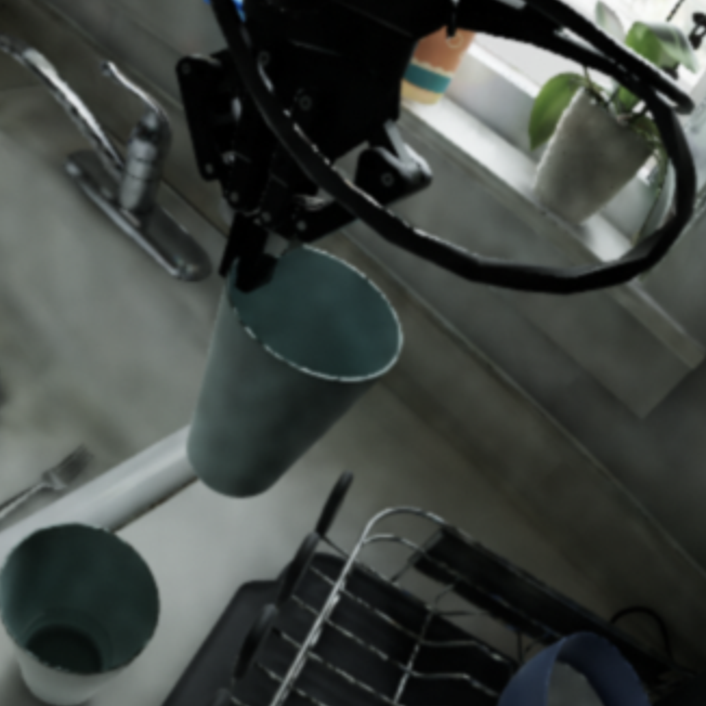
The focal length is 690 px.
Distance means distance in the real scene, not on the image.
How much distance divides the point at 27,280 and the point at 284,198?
0.658 meters

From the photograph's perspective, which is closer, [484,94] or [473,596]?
[473,596]

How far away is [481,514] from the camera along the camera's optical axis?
0.676 m

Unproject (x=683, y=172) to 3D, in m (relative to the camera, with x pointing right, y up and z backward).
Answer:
(0.067, 0.037, -0.124)

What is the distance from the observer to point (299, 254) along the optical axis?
0.346 metres

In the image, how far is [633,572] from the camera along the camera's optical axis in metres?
0.667

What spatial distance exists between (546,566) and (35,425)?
1.925 feet

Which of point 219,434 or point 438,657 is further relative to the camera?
point 438,657

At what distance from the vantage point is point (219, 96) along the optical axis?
12.06 inches

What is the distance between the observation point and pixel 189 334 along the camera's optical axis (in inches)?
26.78

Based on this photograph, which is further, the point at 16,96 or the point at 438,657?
the point at 16,96

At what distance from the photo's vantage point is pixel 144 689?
0.418 meters

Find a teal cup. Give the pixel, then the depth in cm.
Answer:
(282, 364), 28.3 cm

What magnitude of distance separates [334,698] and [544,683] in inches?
6.21

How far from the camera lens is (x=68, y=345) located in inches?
31.18

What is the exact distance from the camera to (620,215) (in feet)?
2.118

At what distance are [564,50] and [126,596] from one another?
364 millimetres

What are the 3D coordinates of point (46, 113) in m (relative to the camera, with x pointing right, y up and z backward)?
(-0.415, 0.330, -0.835)
